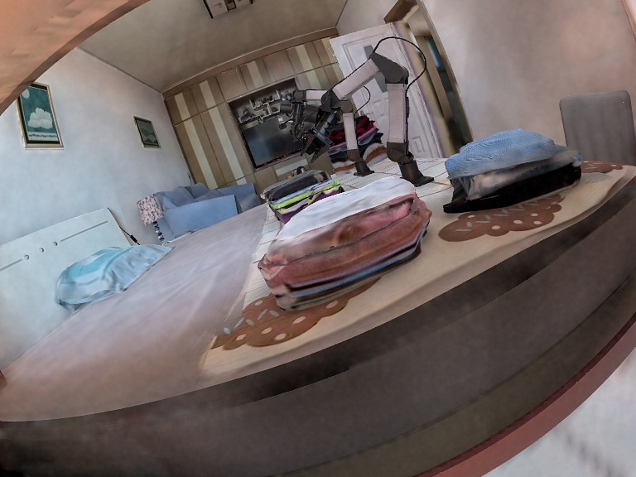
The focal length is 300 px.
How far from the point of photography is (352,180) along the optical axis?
148.0 cm

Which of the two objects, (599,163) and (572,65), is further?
(572,65)

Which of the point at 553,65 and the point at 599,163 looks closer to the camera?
the point at 599,163

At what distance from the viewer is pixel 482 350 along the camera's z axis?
345 millimetres

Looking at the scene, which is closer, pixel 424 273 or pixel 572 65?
pixel 424 273

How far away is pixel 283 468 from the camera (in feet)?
1.177

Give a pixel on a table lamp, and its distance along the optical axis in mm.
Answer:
(153, 214), 2363 mm

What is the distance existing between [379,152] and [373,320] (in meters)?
1.659

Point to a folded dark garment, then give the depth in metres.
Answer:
[296, 183], 1.014 metres

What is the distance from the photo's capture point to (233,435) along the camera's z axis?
0.328 meters

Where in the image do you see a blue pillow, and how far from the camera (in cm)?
(103, 274), 115.2 cm

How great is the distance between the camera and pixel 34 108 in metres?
1.196

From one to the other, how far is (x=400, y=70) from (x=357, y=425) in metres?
0.900

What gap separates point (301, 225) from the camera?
547mm

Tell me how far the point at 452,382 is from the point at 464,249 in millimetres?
188

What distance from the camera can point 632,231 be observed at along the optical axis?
0.356 m

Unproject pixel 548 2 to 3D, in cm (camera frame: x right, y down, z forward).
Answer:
(129.6, -132.4, 91.8)

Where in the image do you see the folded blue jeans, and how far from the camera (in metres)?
[496, 147], 0.540 metres

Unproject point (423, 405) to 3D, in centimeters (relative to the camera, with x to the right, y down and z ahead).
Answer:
(14.9, 23.6, 35.5)

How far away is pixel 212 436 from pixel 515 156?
2.180 feet

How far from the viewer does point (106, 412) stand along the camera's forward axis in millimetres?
350
